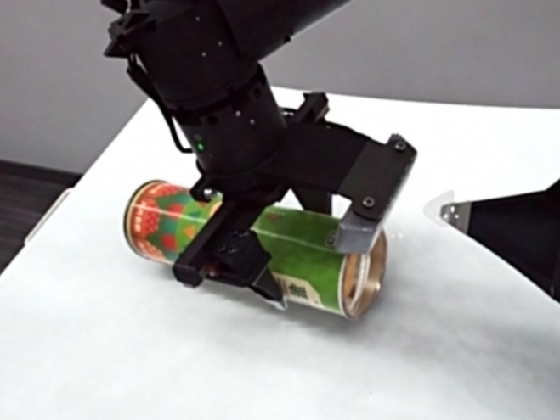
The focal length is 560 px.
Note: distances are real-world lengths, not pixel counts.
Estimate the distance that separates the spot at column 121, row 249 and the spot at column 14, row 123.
1.288 m
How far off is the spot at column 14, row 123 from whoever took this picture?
1.636 m
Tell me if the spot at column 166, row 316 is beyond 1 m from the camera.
no
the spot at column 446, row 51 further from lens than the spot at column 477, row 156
yes
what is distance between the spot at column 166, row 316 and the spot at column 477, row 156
0.303 m
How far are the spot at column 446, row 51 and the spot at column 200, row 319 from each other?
0.638 m
